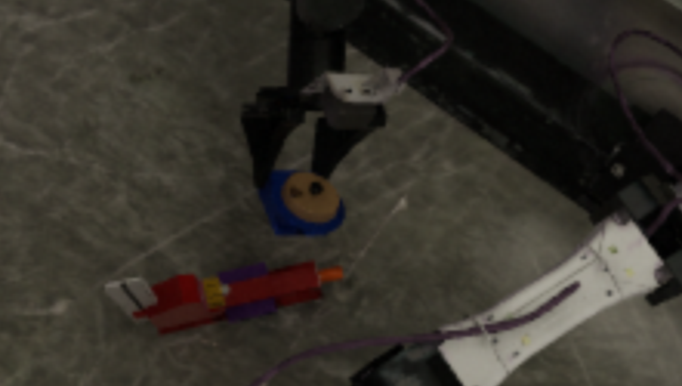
What's the camera-distance offset of pixel (479, 23) beyond the tan disc @ (316, 205)?
Options: 0.21 m | 0.66 m | 1.15 m | 0.37 m
0.21 m
what is distance between pixel (507, 94) and the tan disc @ (316, 205)
Options: 0.48 m | 0.13 m | 0.31 m | 0.20 m
0.31 m
camera to pixel (393, 186) distance pls
Options: 2.70 m | 1.52 m | 0.85 m
1.52 m
How far away does pixel (251, 335) sit from the point where this was shot?
Options: 5.82 m | 11.55 m | 1.48 m | 2.93 m
1.48 m
What's the camera depth reading for pixel (507, 94)?
Options: 0.96 m | 1.54 m
1.54 m
Estimate how far from the lens pixel (538, 81) is.
Options: 3.67 m | 1.54 m | 1.00 m | 2.38 m
1.54 m
What's the z-distance of pixel (436, 32) from the camera?
Options: 0.95 m | 1.56 m | 2.54 m
1.56 m
Camera-to-pixel (501, 223) range?
Options: 0.15 m | 0.70 m | 1.51 m | 0.33 m
1.51 m
